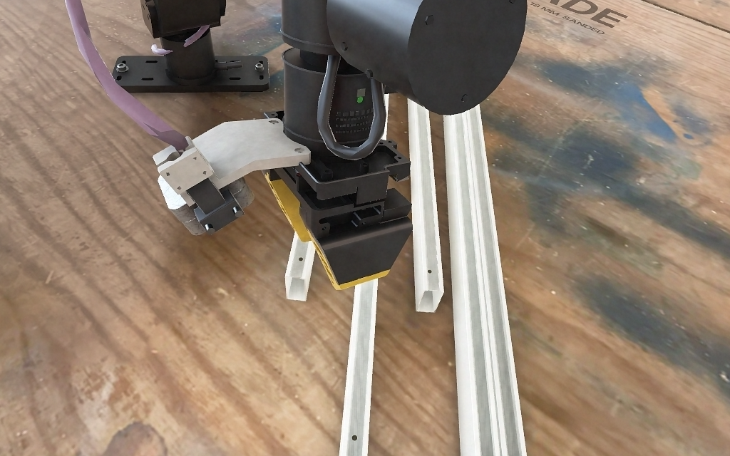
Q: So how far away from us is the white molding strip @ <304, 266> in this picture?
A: About 41.4 centimetres
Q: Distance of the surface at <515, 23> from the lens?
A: About 17.6 centimetres
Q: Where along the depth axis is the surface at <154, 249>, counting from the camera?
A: About 45.7 centimetres
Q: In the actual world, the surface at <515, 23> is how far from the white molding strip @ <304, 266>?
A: About 28.6 centimetres
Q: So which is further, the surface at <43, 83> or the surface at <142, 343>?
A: The surface at <43, 83>
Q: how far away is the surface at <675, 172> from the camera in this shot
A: About 60.9 centimetres
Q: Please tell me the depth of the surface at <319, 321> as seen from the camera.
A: About 42.5 centimetres
